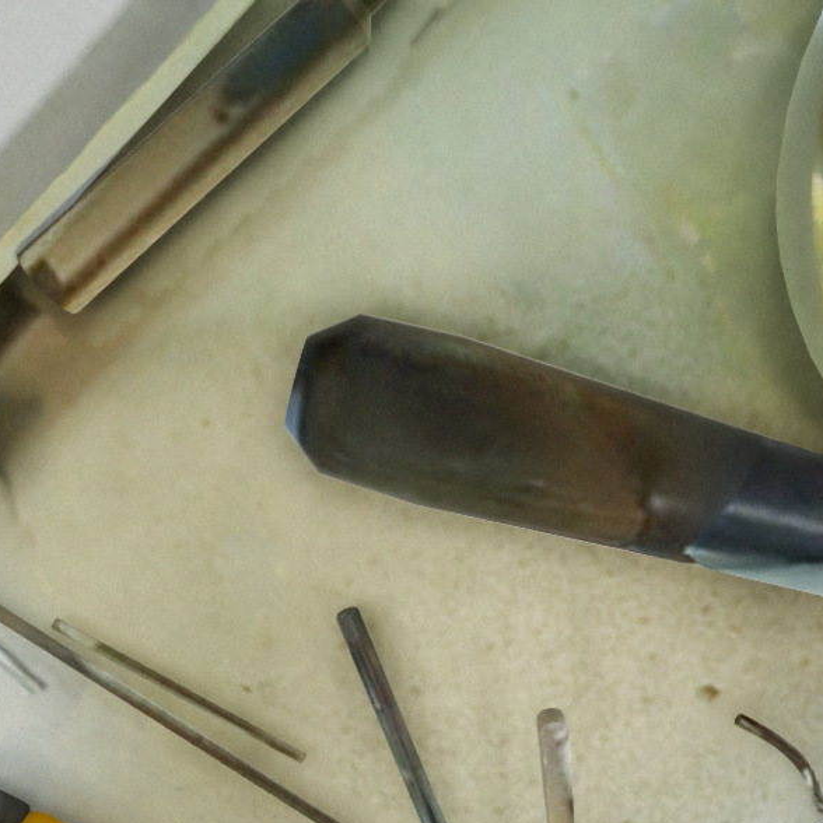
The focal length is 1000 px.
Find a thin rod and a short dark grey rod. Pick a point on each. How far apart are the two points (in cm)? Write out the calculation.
Thin rod: pixel (213, 707), depth ~ 19.1 cm
Short dark grey rod: pixel (391, 725), depth ~ 19.1 cm
Offset across the image ~ 3.4 cm
Depth offset = 19.1 - 19.1 = 0.0 cm
Distance = sqrt(offset across the image**2 + depth offset**2) = sqrt(3.4**2 + 0.0**2) = 3.4 cm
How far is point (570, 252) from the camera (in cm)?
17.7
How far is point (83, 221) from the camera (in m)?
0.160
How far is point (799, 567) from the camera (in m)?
0.170
